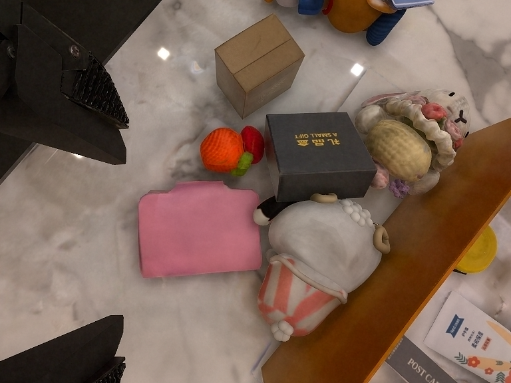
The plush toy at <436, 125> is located 8.5 inches from the end effector's fingertips.
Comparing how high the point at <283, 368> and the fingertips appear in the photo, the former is lower.
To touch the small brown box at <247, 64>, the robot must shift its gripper 2.6 inches right, 5.1 inches up and 1.3 inches forward.
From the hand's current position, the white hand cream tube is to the right.
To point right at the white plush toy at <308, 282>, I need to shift 4.3 inches right and 1.3 inches down.
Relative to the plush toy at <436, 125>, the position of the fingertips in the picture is lower.
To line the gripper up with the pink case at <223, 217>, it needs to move 1.7 inches right.
